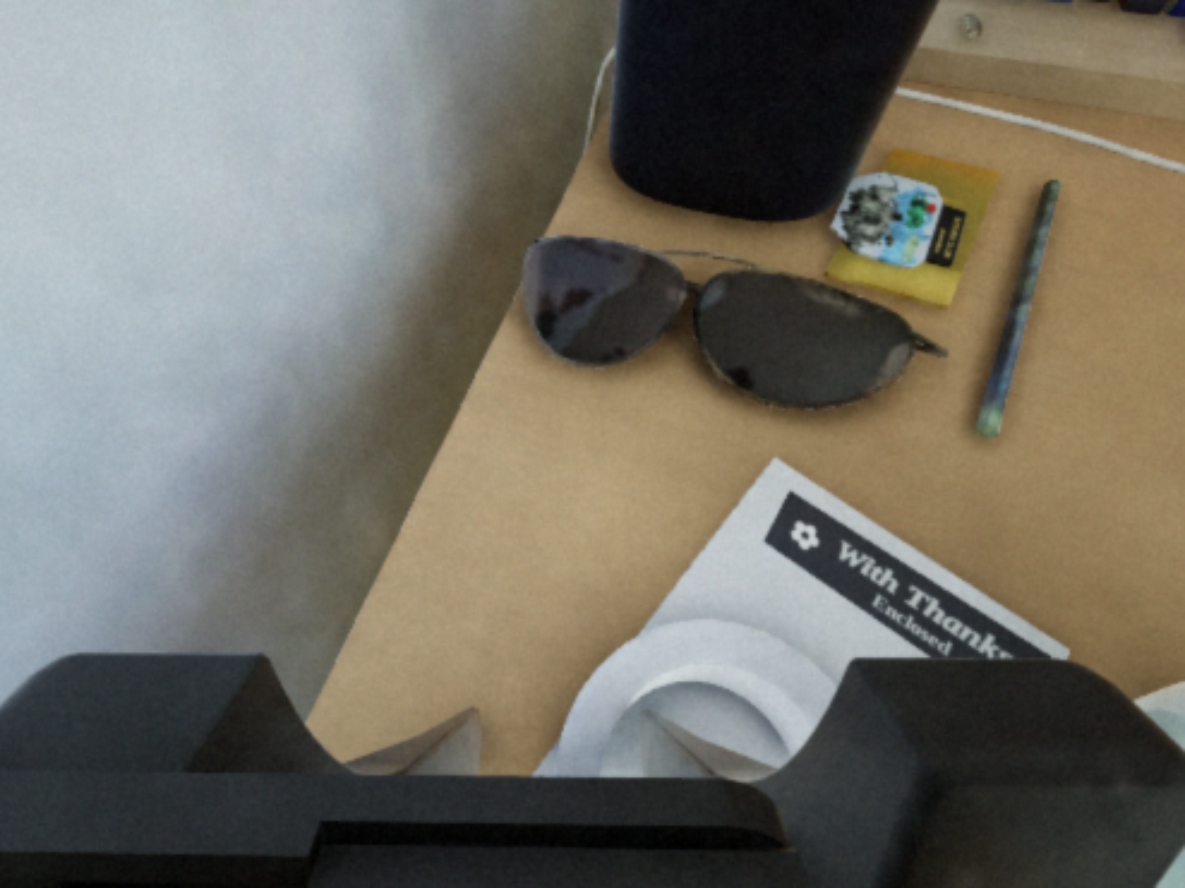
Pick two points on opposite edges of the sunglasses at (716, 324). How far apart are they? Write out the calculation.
Physical size ≈ 14.4 cm
Opposite edges: (523, 285), (908, 363)
Apparent size = sqrt((908 - 523)^2 + (363 - 285)^2) = 393 px
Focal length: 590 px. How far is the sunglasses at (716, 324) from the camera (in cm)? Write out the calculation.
Depth = focal length * physical size / apparent size = 590 * 14.4 / 393 = 21.6 cm
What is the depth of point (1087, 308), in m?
0.238
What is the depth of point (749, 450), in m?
0.210
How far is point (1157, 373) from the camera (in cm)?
22.1
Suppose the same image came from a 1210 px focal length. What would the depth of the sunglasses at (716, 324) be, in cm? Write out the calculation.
Depth = focal length * physical size / apparent size = 1210 * 14.4 / 393 = 44.3 cm
